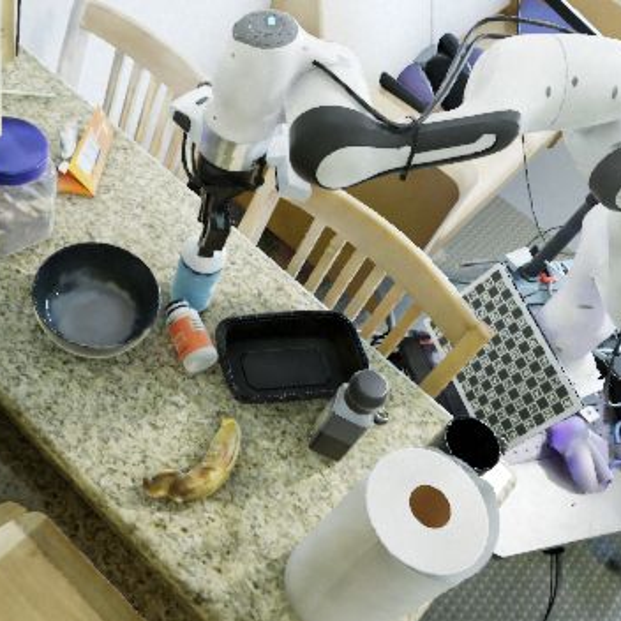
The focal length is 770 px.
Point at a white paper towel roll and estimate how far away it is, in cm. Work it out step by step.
Location: (360, 558)
Edges: (342, 498), (439, 595)
Size in the image = √((439 - 342)² + (595 - 498)²) = 137 px
True size ≈ 13.5 cm
Depth = focal length · true size / size in the image = 770 · 13.5 / 137 = 75.9 cm
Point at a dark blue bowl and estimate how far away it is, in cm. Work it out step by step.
Location: (117, 293)
Edges: (32, 299), (160, 299)
Size in the image = 160 - 32 = 128 px
True size ≈ 18.2 cm
Depth = focal length · true size / size in the image = 770 · 18.2 / 128 = 109.5 cm
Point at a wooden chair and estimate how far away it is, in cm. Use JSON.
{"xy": [157, 48], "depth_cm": 144.9}
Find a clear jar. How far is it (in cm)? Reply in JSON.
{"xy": [25, 214], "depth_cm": 113.1}
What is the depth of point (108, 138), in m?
1.359
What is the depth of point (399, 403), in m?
1.189
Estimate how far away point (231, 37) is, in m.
0.818
